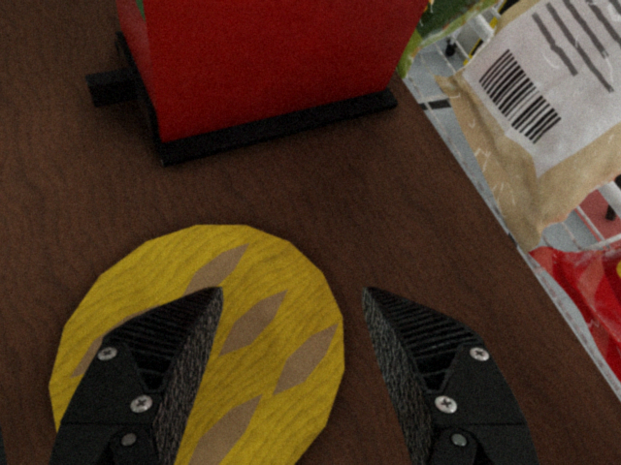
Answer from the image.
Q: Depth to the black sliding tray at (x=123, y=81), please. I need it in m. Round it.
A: 0.25
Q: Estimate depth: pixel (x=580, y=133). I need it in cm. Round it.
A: 26
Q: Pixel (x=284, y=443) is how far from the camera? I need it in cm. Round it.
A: 20
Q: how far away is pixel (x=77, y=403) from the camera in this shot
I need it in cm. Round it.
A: 11
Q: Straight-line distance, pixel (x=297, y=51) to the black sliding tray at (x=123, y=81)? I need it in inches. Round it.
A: 4
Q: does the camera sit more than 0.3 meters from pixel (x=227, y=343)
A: No
